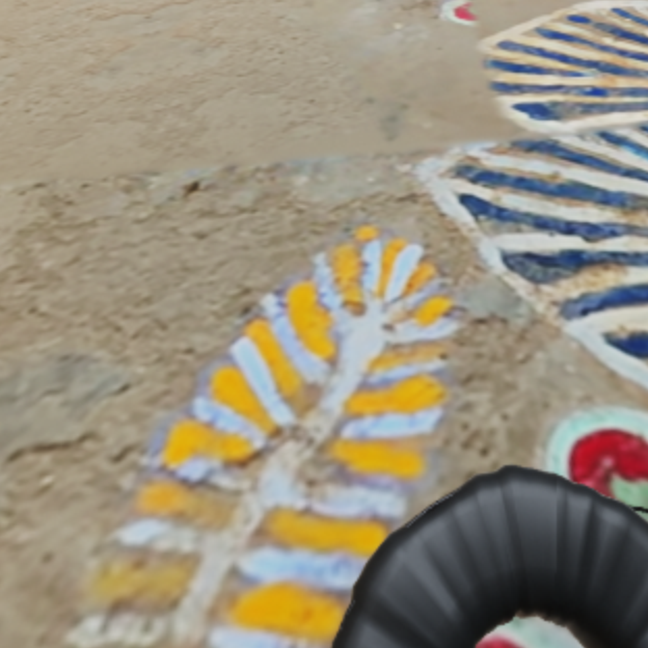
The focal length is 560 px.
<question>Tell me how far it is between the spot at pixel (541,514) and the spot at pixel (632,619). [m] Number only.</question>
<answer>0.022</answer>
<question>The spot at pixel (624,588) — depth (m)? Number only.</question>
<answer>0.107</answer>
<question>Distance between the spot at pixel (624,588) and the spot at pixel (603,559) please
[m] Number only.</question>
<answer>0.005</answer>
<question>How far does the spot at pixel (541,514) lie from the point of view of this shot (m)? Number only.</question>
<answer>0.114</answer>
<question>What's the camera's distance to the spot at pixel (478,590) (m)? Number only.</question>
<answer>0.112</answer>
